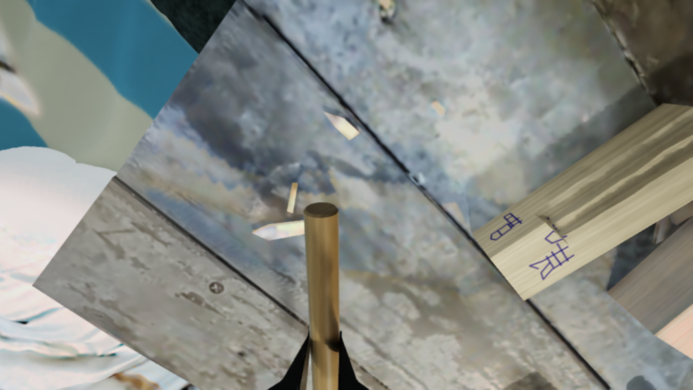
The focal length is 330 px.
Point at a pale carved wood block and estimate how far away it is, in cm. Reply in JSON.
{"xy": [662, 178], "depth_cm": 13.3}
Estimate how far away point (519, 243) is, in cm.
14.4
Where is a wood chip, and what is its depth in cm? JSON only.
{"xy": [279, 227], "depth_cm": 16.6}
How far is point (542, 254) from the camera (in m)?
0.146
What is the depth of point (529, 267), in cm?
14.8
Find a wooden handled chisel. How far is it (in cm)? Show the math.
Location: (323, 374)
Edge pixels: (308, 296), (339, 296)
Span in pixels = 339 - 308 = 31 px
True span ≈ 1.2 cm
Depth = focal length * true span / span in pixels = 330 * 1.2 / 31 = 12.8 cm
